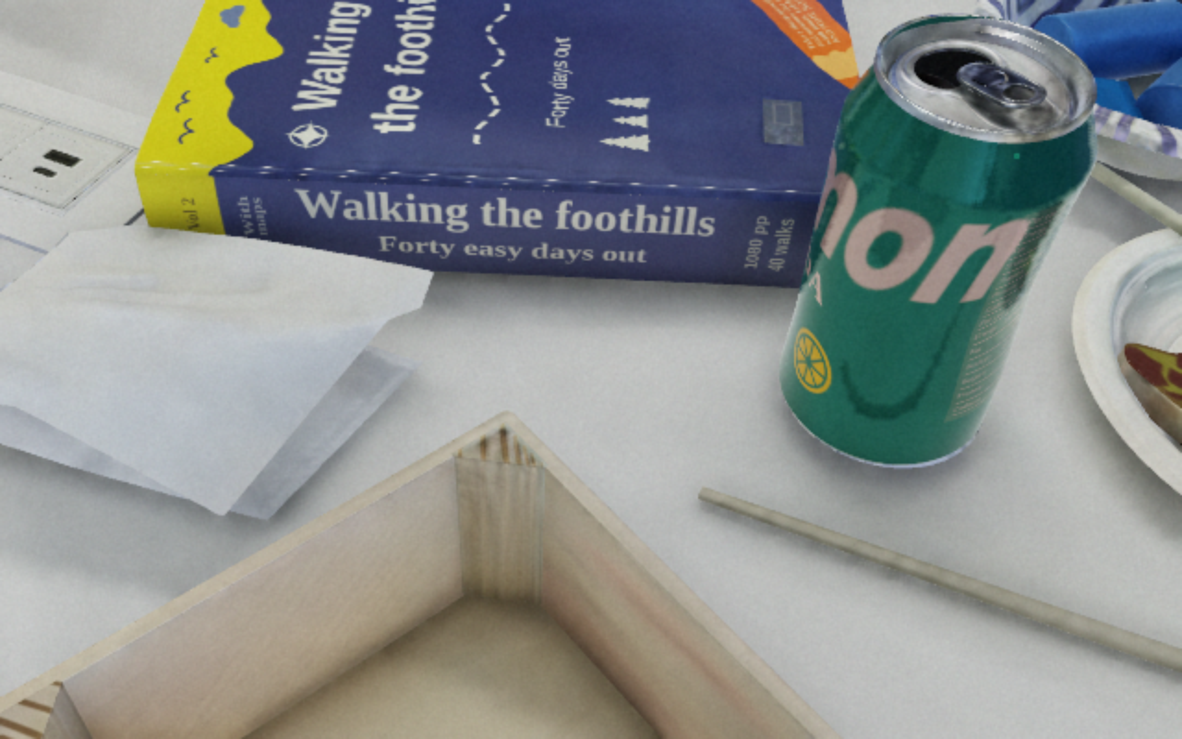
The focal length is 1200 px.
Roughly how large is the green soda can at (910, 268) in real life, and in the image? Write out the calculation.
Actual span ≈ 12.7 cm
Endpoints: (832, 448), (1017, 22)
Span in the image = √((1017 − 832)² + (448 − 22)²) = 464 px
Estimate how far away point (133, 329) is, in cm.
32.4
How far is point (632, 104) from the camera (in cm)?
41.2
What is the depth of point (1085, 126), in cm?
28.7
